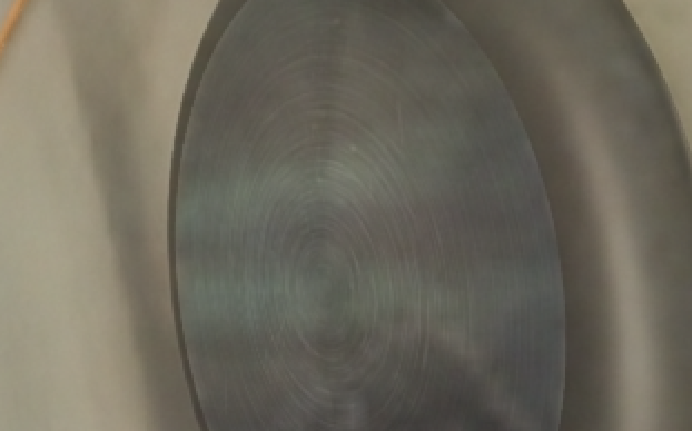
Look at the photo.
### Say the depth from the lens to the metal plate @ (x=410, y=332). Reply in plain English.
That's 30.2 centimeters.

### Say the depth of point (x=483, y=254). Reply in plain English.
That's 27.6 centimeters.

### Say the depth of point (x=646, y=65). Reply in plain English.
That's 25.1 centimeters.

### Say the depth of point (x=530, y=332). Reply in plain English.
That's 26.4 centimeters.

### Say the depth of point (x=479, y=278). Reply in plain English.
That's 27.8 centimeters.

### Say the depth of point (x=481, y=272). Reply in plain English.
That's 27.7 centimeters.

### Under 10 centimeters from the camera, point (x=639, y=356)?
no

